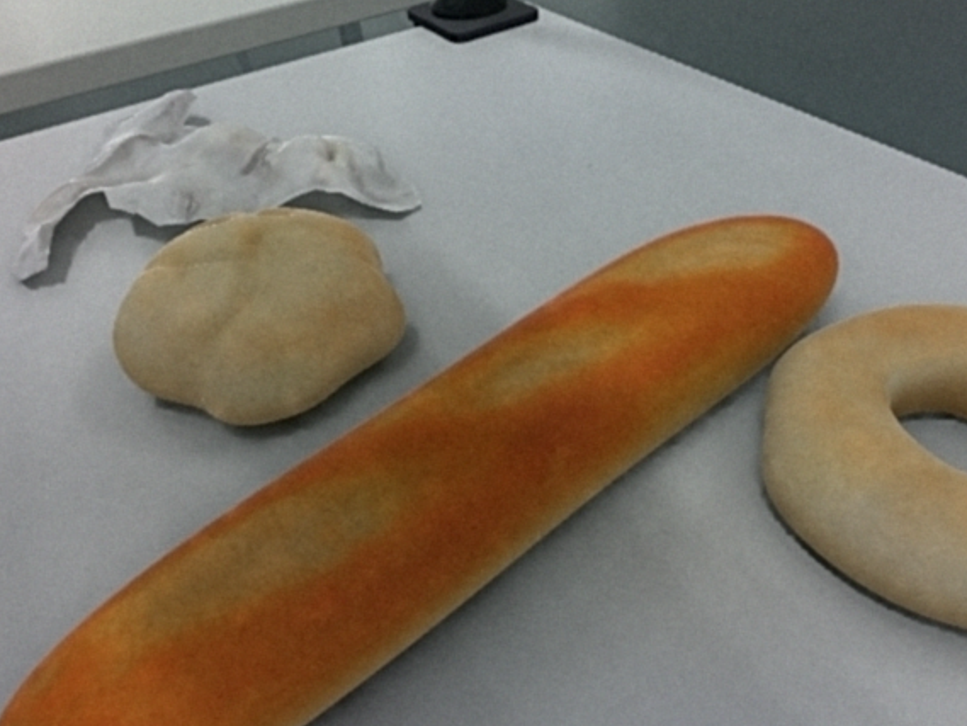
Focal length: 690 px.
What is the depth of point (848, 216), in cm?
29.7
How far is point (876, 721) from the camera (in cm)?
15.5
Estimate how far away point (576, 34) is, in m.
0.48
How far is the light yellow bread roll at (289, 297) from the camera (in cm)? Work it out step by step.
Real size ≈ 9.5 cm
Edge pixels: (129, 378), (379, 253)
Size in the image = √((379 - 129)² + (378 - 253)²) = 280 px
Depth = focal length × real size / size in the image = 690 × 9.5 / 280 = 23.4 cm
